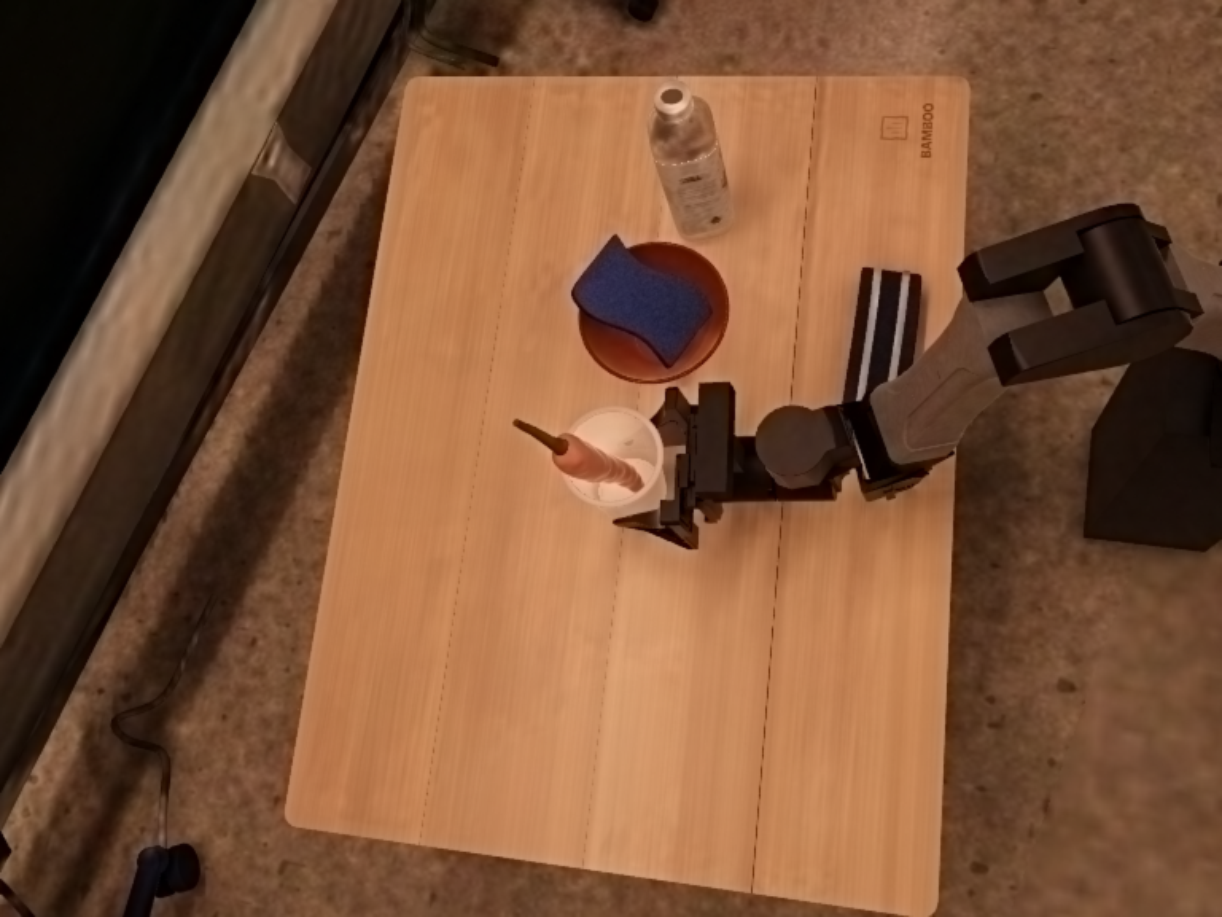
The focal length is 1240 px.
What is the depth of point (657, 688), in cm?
113.5
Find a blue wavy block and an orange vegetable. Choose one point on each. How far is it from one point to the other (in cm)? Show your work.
Blue wavy block: pixel (649, 314), depth ≈ 116.9 cm
Orange vegetable: pixel (600, 462), depth ≈ 105.3 cm
Offset across the image ≈ 14.6 cm
Depth offset = 116.9 − 105.3 = 11.6 cm
Total distance = √(offset across the image² + depth offset²) = √(14.6² + 11.6²) = 18.6 cm
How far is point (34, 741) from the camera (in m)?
1.711
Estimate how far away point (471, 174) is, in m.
1.320
